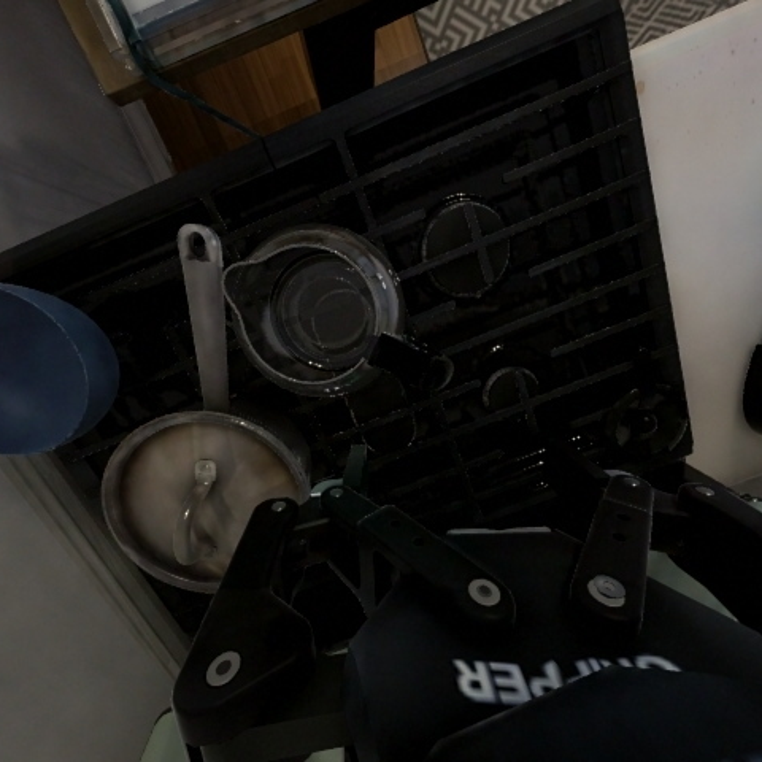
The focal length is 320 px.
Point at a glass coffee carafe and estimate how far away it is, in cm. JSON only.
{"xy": [329, 323], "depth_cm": 35.8}
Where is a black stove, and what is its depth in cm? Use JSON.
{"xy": [81, 242], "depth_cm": 32.9}
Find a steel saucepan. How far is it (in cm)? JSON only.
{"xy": [205, 275], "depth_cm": 24.1}
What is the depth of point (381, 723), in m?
0.05
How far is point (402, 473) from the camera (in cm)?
48.2
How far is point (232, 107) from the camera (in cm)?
109.6
